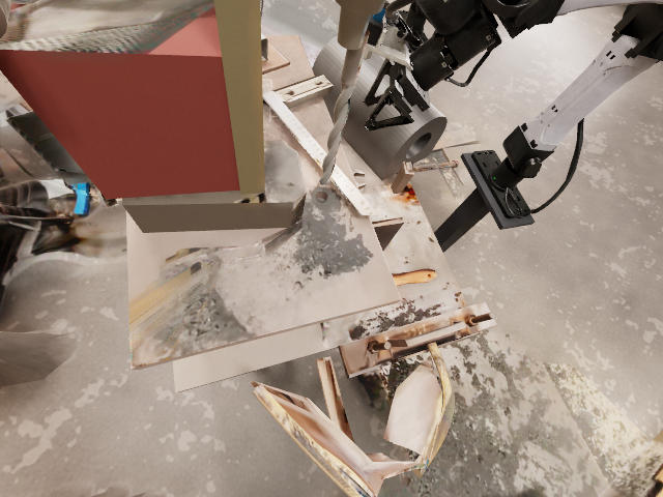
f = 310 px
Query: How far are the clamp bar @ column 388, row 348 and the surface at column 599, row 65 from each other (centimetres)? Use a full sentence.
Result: distance from the clamp bar @ column 388, row 348 to the surface at column 599, row 65 is roughly 57.2 cm
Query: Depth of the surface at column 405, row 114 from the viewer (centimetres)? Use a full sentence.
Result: The z-distance from the camera to the surface at column 405, row 114 is 47.1 cm.
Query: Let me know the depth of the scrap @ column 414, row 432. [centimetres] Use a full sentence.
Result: The scrap @ column 414, row 432 appears at a camera distance of 45.7 cm.
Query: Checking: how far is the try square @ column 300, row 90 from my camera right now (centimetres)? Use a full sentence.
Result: The try square @ column 300, row 90 is at a depth of 56.0 cm.
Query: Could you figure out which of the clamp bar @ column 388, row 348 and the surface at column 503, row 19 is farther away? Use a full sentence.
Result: When the clamp bar @ column 388, row 348 and the surface at column 503, row 19 are compared by camera distance, the farther is the clamp bar @ column 388, row 348.
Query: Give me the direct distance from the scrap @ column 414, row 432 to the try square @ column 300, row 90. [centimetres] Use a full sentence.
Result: The distance from the scrap @ column 414, row 432 to the try square @ column 300, row 90 is 58.7 cm.
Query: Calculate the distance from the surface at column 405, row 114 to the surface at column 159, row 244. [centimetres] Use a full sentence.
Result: In the real scene, the surface at column 405, row 114 and the surface at column 159, row 244 are separated by 39.4 cm, point to point.
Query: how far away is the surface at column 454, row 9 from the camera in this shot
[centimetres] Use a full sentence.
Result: The photo places the surface at column 454, row 9 at a depth of 36.9 cm.
